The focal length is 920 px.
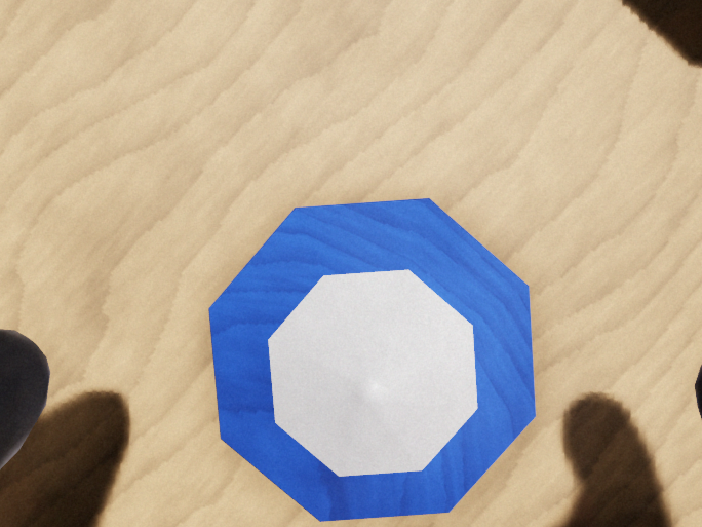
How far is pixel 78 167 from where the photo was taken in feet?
0.423

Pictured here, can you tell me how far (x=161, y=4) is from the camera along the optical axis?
12.7cm

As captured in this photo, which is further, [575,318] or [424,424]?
[575,318]

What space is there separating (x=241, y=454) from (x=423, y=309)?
1.16 inches

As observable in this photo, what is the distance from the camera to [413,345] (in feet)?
0.315

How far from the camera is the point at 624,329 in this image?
12.8cm

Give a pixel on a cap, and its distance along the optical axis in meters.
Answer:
(387, 378), 0.093 meters

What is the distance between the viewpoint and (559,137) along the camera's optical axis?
0.416 ft

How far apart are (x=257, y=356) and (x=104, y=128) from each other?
0.148 feet

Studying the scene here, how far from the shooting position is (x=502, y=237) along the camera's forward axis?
0.128m

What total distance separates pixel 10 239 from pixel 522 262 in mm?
72

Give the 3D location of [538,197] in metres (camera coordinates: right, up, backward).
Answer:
(0.026, 0.009, -0.127)

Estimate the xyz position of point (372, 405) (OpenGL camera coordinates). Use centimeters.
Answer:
(0.2, -1.4, -9.3)

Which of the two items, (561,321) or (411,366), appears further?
(561,321)

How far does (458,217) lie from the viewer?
0.420ft

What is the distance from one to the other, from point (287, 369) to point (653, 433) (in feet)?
0.196

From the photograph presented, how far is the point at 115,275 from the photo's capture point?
13.0 cm
